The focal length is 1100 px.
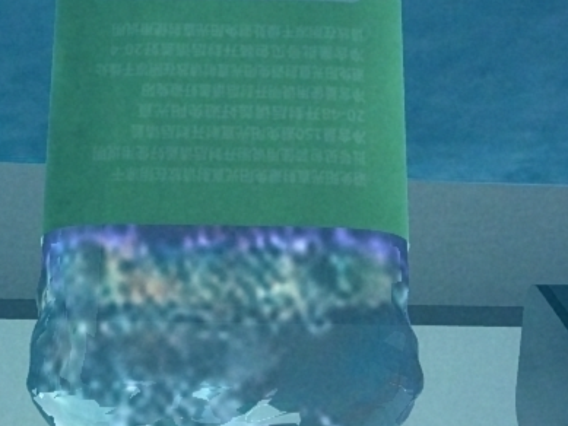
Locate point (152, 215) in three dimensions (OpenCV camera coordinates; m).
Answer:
(-0.018, 0.000, 0.154)

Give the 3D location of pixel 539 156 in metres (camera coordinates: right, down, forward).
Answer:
(0.100, -0.022, 0.435)

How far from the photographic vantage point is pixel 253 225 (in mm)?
154

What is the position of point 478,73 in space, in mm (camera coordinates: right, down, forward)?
(62, -45, 358)

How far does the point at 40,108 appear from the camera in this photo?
0.39 metres

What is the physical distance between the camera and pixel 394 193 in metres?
0.16

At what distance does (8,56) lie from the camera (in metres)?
0.34

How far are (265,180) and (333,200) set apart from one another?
0.01m

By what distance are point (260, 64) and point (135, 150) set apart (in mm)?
22

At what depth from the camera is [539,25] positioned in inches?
12.78

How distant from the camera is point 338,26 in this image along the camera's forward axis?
164mm

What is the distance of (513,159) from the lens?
43.8 cm

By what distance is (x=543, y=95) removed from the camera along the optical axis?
37.5 cm

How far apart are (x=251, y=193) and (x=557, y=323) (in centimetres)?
4.6

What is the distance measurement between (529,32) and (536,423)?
0.21m

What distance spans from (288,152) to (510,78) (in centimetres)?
21.9

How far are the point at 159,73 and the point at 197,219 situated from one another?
0.075 ft

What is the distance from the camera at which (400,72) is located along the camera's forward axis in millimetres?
169
